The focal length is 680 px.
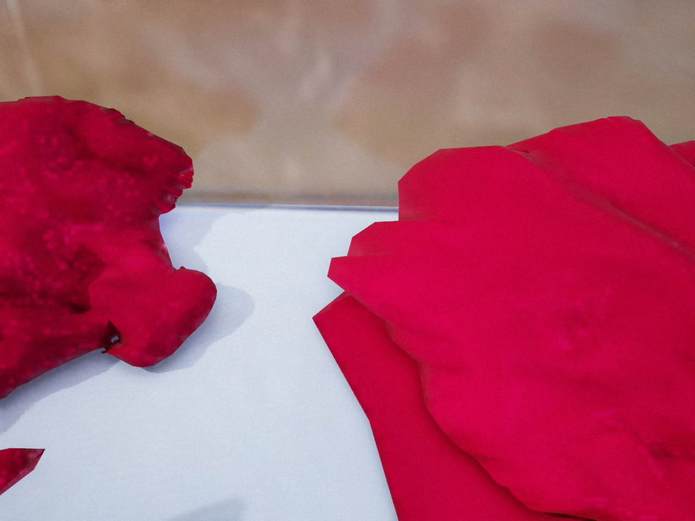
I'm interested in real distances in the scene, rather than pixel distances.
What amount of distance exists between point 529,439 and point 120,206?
225 mm

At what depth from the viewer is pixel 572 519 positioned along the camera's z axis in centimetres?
23.5

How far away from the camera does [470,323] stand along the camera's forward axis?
25.6 centimetres

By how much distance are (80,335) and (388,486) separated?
0.466ft

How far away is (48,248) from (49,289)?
0.067ft

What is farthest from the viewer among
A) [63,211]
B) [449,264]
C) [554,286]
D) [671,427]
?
[63,211]

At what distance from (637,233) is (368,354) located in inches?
4.71

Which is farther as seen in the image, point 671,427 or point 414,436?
point 414,436

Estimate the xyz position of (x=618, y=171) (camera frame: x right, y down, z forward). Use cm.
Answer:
(11.6, -3.8, 28.9)

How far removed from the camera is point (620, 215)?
0.260 metres

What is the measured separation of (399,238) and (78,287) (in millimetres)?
147

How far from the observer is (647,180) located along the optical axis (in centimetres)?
28.4

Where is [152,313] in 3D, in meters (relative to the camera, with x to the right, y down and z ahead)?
(-0.085, 0.023, 0.294)

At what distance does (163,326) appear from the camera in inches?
11.44

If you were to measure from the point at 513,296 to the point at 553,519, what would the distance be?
79mm

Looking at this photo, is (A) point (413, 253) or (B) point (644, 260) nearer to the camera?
(B) point (644, 260)

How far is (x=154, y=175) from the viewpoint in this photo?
1.178 feet

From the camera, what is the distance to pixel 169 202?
371 millimetres

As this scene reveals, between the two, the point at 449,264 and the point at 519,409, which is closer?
the point at 519,409

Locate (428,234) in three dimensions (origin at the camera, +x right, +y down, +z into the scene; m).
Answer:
(0.034, -0.011, 0.289)

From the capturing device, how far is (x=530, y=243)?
259 millimetres

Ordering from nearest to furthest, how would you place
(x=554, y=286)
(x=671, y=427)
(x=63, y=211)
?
1. (x=671, y=427)
2. (x=554, y=286)
3. (x=63, y=211)

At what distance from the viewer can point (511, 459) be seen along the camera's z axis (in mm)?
235
